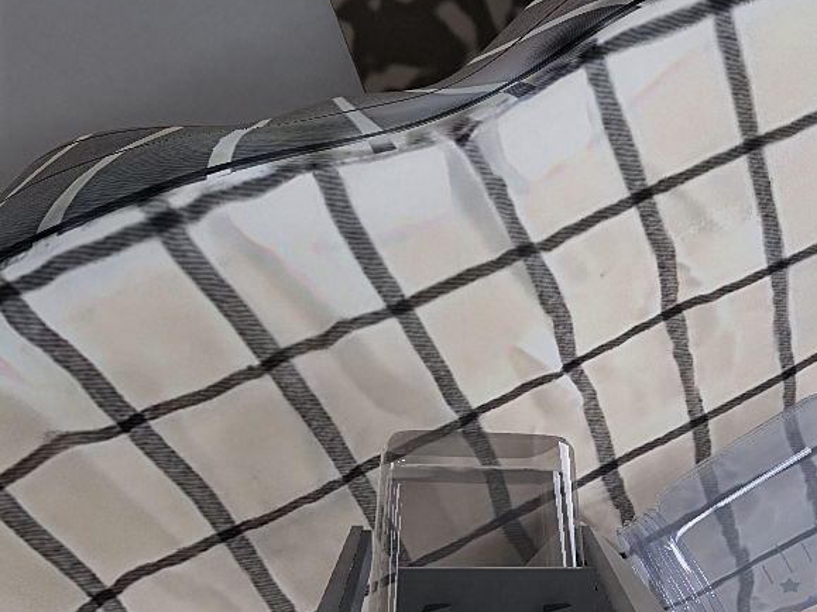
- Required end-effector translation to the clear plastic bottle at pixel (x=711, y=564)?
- 9.9 cm to the right, 3.5 cm down and 5.1 cm forward to get there.
